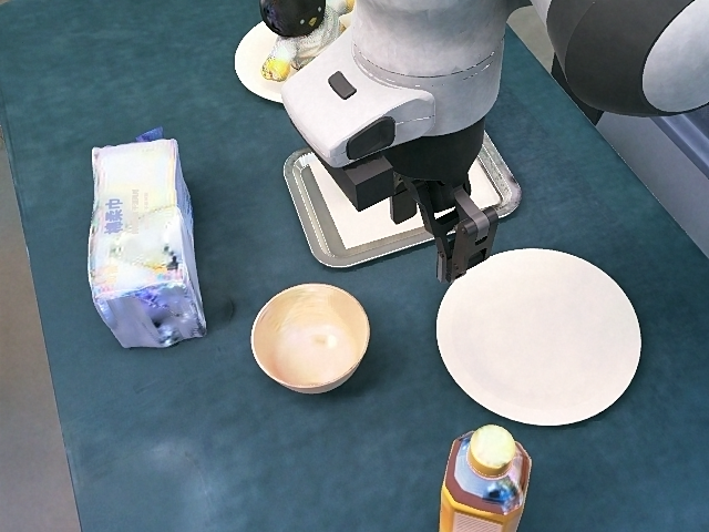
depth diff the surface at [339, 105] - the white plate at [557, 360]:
-354 millimetres
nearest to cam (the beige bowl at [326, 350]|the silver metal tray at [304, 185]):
the beige bowl
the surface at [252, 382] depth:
802 millimetres
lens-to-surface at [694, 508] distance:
694 millimetres
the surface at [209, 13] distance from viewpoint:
1163 millimetres
